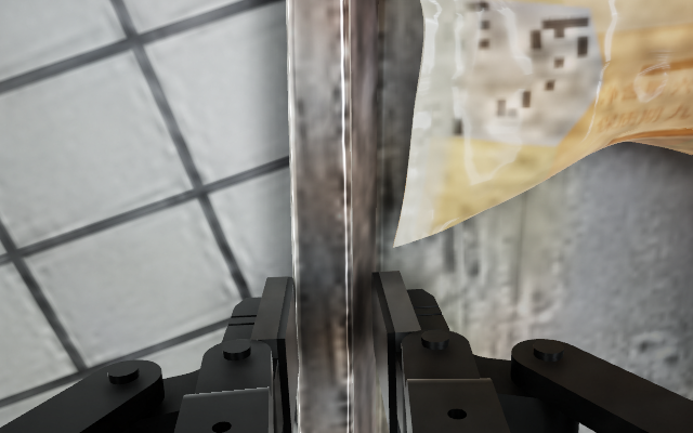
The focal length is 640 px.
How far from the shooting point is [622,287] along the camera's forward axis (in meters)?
0.178

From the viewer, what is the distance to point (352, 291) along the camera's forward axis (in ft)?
0.491

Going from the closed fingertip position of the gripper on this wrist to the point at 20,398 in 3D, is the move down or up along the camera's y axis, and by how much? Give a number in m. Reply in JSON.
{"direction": "down", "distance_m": 0.024}

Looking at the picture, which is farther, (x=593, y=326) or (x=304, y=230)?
(x=593, y=326)

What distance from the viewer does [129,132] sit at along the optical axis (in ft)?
0.492

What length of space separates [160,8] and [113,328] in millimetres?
83

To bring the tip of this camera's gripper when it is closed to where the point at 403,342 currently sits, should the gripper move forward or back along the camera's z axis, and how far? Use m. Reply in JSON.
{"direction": "back", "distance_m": 0.038}

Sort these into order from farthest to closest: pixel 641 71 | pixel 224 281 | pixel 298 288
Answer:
pixel 224 281
pixel 298 288
pixel 641 71

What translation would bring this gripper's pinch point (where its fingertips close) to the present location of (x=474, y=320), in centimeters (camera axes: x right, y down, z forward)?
(3.7, 0.3, 2.1)

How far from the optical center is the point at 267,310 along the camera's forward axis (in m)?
0.133

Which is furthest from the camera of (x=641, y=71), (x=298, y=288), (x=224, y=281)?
(x=224, y=281)

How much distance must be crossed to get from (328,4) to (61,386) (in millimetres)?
124

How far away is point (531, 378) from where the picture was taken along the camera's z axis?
103mm

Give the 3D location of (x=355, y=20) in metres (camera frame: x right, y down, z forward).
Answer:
(0.002, -0.040, 0.131)

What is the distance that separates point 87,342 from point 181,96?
0.234 ft

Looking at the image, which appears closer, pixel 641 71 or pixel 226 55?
pixel 641 71

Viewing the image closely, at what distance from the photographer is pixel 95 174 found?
152mm

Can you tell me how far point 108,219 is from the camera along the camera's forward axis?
15.7cm

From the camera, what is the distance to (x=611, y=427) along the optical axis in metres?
0.091

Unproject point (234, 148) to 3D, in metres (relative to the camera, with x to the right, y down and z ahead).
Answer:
(-0.027, -0.017, 0.156)

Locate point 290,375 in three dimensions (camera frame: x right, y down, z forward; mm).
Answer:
(-11, 32, 128)

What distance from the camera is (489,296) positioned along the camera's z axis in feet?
0.560

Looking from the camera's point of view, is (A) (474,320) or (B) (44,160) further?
(A) (474,320)

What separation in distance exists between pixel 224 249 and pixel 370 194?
42mm

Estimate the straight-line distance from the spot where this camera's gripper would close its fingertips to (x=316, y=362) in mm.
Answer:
11

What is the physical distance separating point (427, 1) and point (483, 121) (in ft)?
0.088

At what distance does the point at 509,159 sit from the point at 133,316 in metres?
0.104
